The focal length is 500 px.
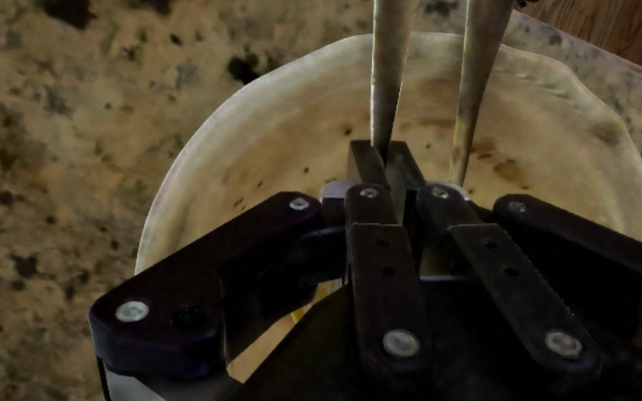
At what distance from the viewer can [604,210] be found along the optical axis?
0.666 feet

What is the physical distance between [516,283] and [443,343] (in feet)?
0.059

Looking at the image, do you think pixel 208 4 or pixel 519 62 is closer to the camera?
pixel 519 62

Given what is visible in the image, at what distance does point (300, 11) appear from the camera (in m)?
0.221

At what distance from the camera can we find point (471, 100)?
176 mm

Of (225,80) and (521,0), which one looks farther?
(521,0)

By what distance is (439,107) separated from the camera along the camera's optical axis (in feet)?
0.686

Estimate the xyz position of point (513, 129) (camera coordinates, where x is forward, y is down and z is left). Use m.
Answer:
(0.206, -0.029, -0.079)

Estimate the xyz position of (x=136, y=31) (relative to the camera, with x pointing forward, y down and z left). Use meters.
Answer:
(0.219, -0.073, 0.080)

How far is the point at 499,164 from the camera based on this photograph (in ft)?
0.752

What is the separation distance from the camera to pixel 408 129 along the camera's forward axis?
227mm

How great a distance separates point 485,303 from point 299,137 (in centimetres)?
13.4

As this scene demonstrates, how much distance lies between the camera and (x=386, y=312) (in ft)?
0.269

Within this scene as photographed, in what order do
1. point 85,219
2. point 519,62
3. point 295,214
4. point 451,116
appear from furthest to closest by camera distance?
1. point 85,219
2. point 451,116
3. point 519,62
4. point 295,214

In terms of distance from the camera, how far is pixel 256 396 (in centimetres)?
7.6

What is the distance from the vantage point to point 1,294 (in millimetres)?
240

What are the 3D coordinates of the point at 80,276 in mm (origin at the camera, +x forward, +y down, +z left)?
(241, 36, 113)

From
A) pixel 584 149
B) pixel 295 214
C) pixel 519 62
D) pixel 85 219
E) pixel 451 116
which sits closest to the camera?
pixel 295 214

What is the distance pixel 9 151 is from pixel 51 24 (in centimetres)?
5.9

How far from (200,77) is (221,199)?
2.43 inches

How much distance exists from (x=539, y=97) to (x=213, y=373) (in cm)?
15.2

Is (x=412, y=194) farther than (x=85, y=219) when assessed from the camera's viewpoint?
No
